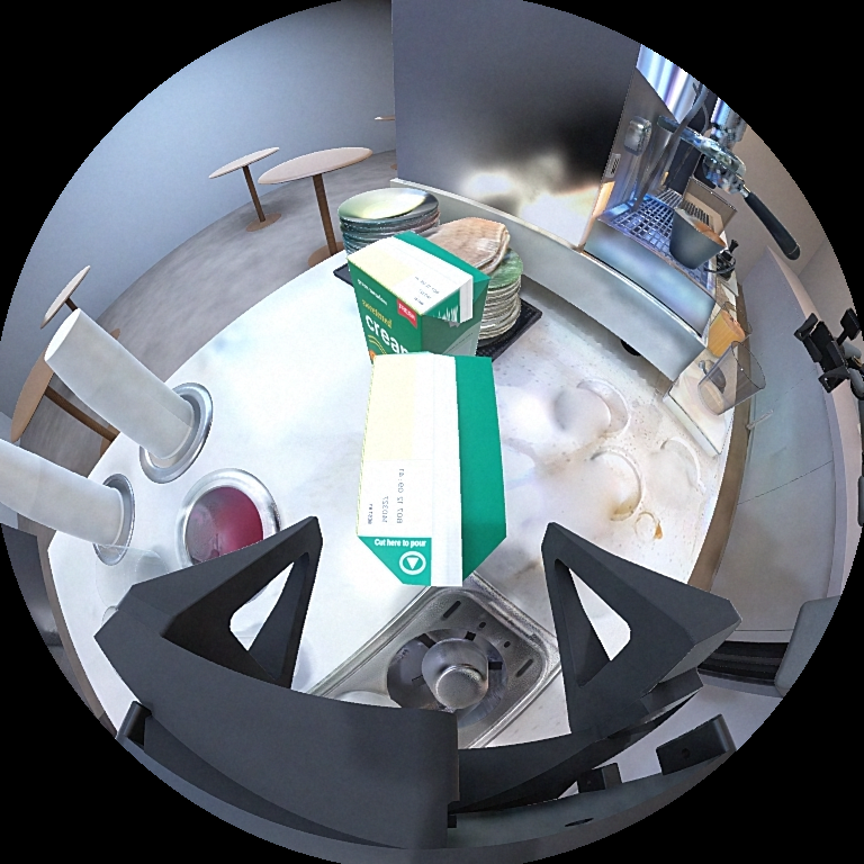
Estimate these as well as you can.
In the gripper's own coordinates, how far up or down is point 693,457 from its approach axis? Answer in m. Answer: Down: 0.071 m
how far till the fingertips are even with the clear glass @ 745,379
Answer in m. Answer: 0.156 m
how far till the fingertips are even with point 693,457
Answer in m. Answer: 0.186 m
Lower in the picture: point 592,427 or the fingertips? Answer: The fingertips
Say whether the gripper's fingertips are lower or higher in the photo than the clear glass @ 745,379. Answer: Lower
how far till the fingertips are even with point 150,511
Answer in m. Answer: 0.109 m
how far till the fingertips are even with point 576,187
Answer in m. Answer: 0.237 m
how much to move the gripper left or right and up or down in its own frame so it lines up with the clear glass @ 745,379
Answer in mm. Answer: Right: 387 mm and up: 50 mm
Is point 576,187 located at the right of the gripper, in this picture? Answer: Yes
